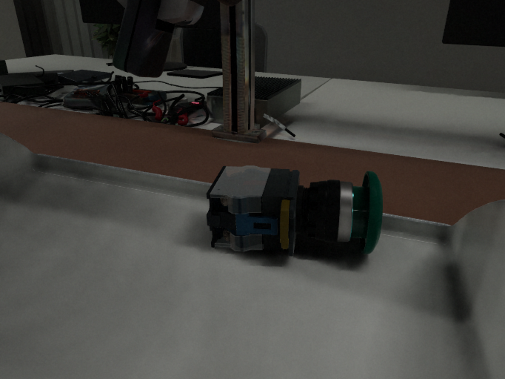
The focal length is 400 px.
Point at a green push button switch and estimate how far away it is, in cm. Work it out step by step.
Pixel: (237, 222)
Edge pixels: (209, 207), (382, 216)
Size in pixels = √((382 − 209)² + (216 − 207)²) = 173 px
True size ≈ 7.8 cm
Depth = focal length × true size / size in pixels = 400 × 7.8 / 173 = 18.0 cm
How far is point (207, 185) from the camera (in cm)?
22.7
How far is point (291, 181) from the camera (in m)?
0.188
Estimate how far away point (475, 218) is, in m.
0.168
